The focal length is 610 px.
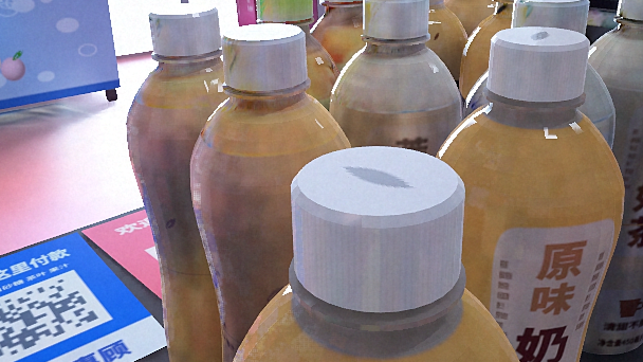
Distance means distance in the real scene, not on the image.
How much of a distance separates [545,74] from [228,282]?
136mm

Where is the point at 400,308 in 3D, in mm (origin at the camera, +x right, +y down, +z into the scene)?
(13, 21, 101)

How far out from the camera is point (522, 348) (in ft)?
0.719

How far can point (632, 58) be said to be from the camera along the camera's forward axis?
29.7 cm

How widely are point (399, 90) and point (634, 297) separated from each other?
18.8cm

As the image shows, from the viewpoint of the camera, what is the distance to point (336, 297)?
103mm

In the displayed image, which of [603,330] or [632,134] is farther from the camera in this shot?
[603,330]

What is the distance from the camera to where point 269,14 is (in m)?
0.318

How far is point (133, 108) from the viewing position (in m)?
0.274

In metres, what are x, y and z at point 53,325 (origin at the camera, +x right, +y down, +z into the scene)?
(-0.179, 0.096, 0.408)

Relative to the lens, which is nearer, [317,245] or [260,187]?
[317,245]

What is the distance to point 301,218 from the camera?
102 mm

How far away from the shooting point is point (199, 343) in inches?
12.36

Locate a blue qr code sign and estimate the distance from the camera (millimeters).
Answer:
[21,338], 398 millimeters

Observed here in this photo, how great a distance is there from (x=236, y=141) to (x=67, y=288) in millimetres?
293

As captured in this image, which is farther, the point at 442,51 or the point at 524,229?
the point at 442,51

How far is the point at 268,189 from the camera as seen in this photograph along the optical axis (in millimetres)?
213

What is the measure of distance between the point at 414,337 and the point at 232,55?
136mm
